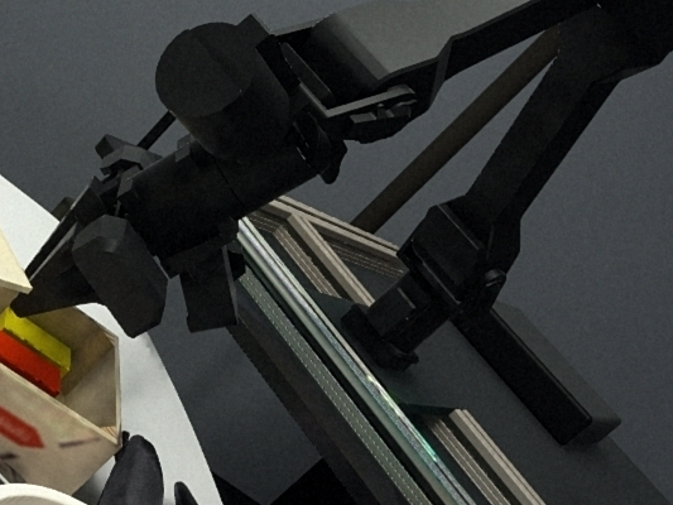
(1) Work out how much farther the point at (138, 112) lies from the camera than the point at (187, 453) does. [inches]
Solution: about 46.9 inches
(2) How much farther into the scene does the point at (508, 451) lie than the point at (294, 107), in inches?
Solution: about 25.8 inches
(3) For the log: distance between the point at (159, 423) and the point at (294, 107), in inches?
Solution: about 13.9 inches
(4) I'm trying to figure out how much farther back the point at (601, 239) is than the point at (159, 423). Any idea, in inches?
Solution: about 60.0 inches
(5) Distance of the point at (138, 112) relative to the point at (601, 239), in inches?
Solution: about 41.7 inches
(6) How far into the scene is the point at (518, 142), counting from the camera, in inches?
Solution: about 32.6 inches
